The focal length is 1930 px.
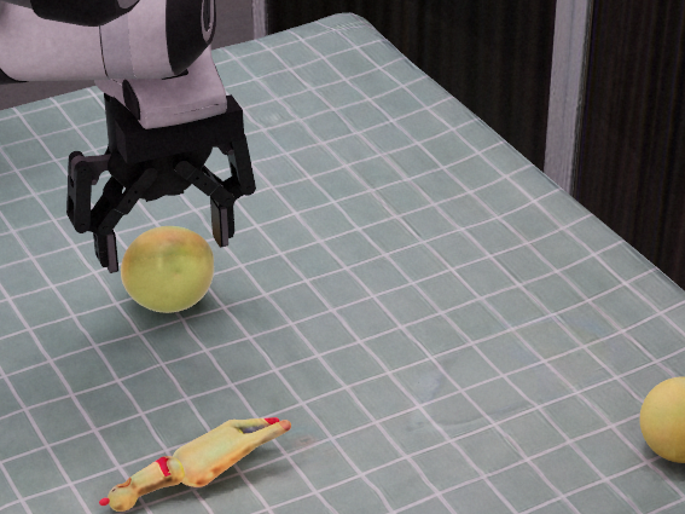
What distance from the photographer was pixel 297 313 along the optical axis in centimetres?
158.4

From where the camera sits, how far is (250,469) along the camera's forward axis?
142.9cm

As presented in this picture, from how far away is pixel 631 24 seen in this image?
6.226ft

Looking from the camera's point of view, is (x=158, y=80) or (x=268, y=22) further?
(x=268, y=22)

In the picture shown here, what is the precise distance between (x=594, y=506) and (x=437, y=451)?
4.98 inches

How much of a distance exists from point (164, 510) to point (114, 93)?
1.005ft

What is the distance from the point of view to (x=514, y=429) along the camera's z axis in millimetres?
1459

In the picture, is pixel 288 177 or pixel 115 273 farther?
pixel 288 177

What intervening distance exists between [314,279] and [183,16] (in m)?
0.39

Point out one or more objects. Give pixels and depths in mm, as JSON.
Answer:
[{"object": "yellow rubber chicken", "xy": [184, 463], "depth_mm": 1397}]

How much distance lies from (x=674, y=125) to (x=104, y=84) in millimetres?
643

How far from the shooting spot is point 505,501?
1.40 metres

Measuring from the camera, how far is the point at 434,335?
155.8cm

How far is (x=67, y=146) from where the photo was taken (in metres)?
1.80

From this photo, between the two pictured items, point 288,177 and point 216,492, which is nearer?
point 216,492

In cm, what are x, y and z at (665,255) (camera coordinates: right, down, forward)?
(31.9, -0.1, 190.8)

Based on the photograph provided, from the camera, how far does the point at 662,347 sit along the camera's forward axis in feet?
5.04

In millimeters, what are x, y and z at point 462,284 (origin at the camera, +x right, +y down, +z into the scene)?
(100, 23, 1611)
